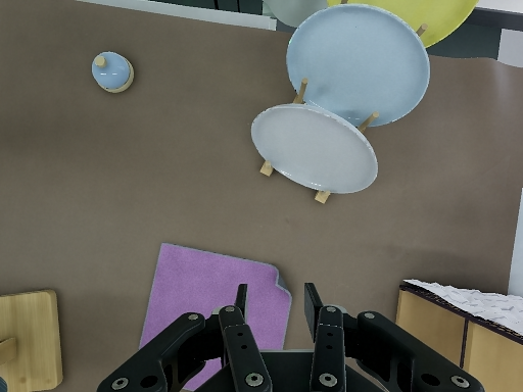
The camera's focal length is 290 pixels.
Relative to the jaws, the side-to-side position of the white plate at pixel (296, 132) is 3.8 cm to the right.
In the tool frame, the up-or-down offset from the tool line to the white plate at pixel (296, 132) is 13.6 cm up.
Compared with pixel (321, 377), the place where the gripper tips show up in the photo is higher.
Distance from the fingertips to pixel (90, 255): 44.3 cm.
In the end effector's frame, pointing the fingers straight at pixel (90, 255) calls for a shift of 31.5 cm to the left and 7.0 cm down.
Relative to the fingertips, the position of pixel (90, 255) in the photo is higher.
